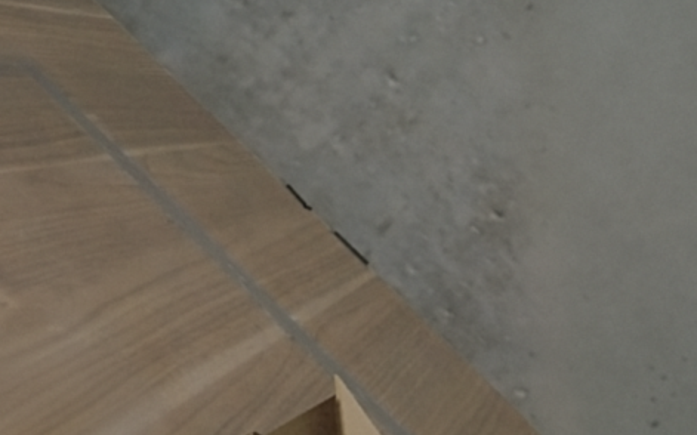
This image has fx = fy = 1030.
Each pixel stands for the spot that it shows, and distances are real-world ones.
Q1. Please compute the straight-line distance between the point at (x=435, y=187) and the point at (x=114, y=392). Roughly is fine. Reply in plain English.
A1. Going straight from the point at (x=435, y=187) to the point at (x=114, y=392) covers 0.46 m.

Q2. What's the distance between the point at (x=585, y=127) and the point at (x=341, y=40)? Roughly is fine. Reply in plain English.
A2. From the point at (x=585, y=127) to the point at (x=341, y=40) it is 0.23 m.

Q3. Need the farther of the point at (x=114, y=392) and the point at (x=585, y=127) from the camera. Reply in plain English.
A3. Of the point at (x=114, y=392) and the point at (x=585, y=127), the more remote from the camera is the point at (x=585, y=127).

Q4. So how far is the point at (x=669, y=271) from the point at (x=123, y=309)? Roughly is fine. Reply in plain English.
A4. Measured point to point, the point at (x=669, y=271) and the point at (x=123, y=309) are 0.49 m apart.

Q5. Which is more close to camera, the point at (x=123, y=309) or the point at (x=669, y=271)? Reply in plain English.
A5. Of the two, the point at (x=123, y=309) and the point at (x=669, y=271), the one nearest the camera is the point at (x=123, y=309).

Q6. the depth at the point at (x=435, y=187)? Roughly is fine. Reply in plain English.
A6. In camera coordinates, the point at (x=435, y=187) has a depth of 0.91 m.

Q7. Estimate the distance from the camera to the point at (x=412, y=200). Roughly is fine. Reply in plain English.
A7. The point at (x=412, y=200) sits 0.92 m from the camera.

